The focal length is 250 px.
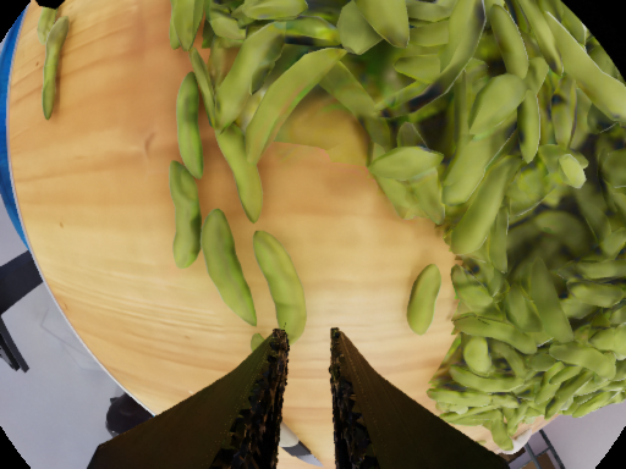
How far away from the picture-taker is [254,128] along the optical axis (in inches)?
2.82

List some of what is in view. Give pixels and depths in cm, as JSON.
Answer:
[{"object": "green pod", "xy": [512, 40], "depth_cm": 3.4}, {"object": "short loose pod", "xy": [422, 297], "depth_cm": 10.1}]

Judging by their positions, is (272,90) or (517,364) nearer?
(272,90)

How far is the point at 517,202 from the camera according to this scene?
73mm

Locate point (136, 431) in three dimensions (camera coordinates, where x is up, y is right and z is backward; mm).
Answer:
(-33, -30, -26)

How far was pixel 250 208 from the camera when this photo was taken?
8.8 centimetres

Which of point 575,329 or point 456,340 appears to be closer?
point 575,329

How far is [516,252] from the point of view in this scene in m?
0.091

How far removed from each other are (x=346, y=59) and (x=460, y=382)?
6.79 inches

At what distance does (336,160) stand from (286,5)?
5.6 centimetres

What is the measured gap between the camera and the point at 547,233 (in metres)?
0.079

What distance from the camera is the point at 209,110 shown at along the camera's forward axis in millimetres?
75

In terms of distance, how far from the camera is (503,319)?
0.098m

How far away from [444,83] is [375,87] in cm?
2.5

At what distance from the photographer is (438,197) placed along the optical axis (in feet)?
0.250

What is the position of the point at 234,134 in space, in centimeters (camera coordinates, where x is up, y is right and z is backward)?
(3.4, -2.7, -7.8)

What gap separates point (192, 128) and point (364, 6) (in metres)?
0.068

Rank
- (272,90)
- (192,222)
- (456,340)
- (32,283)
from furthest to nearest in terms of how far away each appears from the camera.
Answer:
(32,283)
(456,340)
(192,222)
(272,90)
